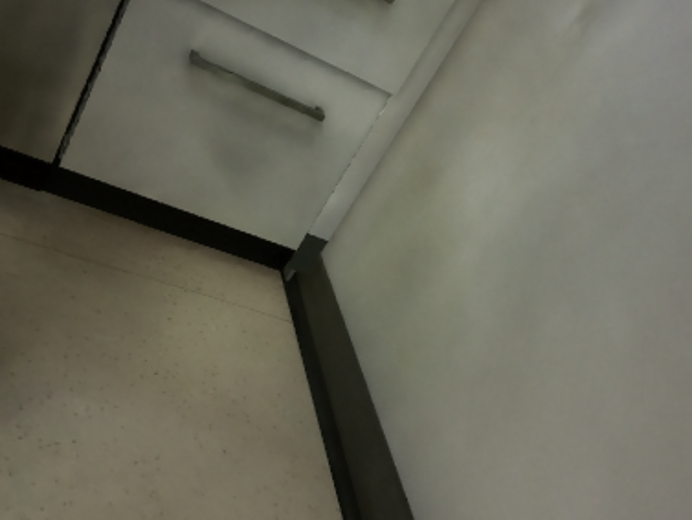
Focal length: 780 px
checking depth order, the drawer at column 210, row 129 or the spot at pixel column 415, row 344 nearer the camera?
=> The spot at pixel column 415, row 344 is closer to the camera.
Report the depth value at the spot at pixel column 382, row 418. In meters, please.
=> Roughly 1.12 metres from the viewpoint.
Which is farther out, the spot at pixel column 109, row 508 or the spot at pixel column 344, row 90?
=> Farther: the spot at pixel column 344, row 90
Estimate how far from the lens the spot at pixel column 265, row 118 is. In meters, please.
=> The depth is 1.30 metres.
